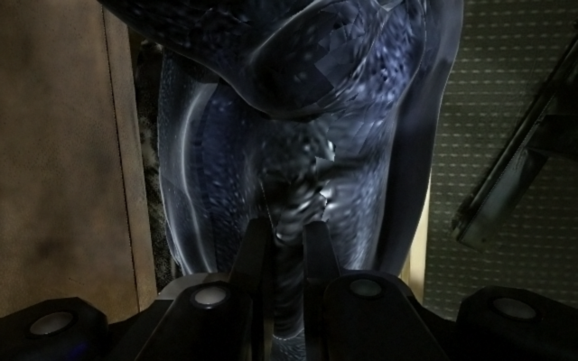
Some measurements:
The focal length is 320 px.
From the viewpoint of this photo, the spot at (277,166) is 9.0 centimeters away.
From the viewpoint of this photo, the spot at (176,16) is 8.0 centimeters away.
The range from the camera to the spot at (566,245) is 82.4 centimeters.
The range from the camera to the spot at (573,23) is 72.6 centimeters.
